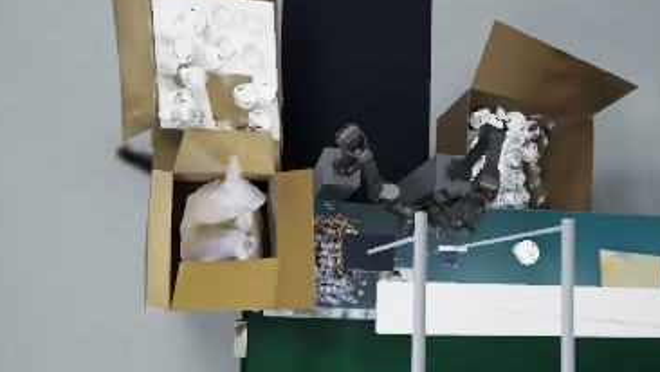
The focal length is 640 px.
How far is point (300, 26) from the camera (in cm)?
321.9
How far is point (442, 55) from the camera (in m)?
3.333
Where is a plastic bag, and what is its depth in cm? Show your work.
Pixel: (233, 228)
Endpoints: (186, 208), (259, 208)
Apparent size = 259 - 186 = 73 px
True size ≈ 26.9 cm
Distance = focal length × true size / apparent size = 640 × 26.9 / 73 = 235.8 cm
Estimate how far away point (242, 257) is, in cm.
226.9
